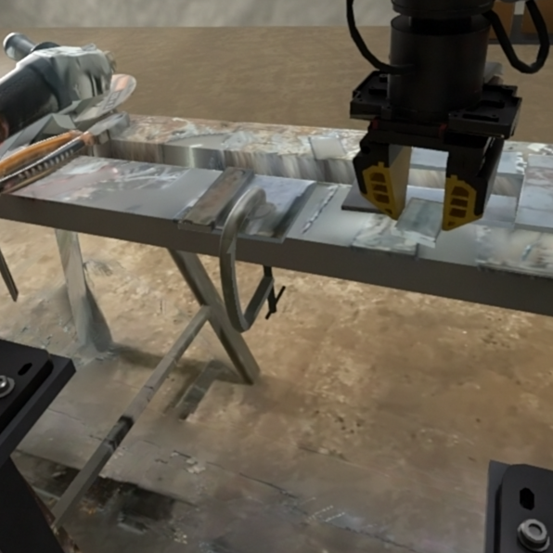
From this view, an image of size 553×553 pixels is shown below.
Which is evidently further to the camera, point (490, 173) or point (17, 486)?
point (17, 486)

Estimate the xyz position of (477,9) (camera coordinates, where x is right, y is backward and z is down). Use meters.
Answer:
(0.109, -0.303, -0.145)

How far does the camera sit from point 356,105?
358 millimetres

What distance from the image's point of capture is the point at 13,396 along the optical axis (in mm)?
338

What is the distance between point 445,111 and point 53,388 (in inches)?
11.49

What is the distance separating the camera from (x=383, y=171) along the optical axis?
37.8 cm

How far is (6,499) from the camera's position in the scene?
460mm

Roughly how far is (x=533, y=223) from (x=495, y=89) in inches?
5.50

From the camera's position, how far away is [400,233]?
41.0 centimetres

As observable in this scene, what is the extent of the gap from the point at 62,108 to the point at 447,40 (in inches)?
20.63

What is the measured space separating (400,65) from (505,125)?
2.65 inches

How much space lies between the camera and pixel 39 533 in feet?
1.661

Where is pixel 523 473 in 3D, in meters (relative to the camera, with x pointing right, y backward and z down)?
(0.111, -0.277, 0.087)

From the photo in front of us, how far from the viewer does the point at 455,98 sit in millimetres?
332

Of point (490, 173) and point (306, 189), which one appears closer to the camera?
point (490, 173)

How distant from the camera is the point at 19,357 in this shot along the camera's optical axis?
0.362 metres
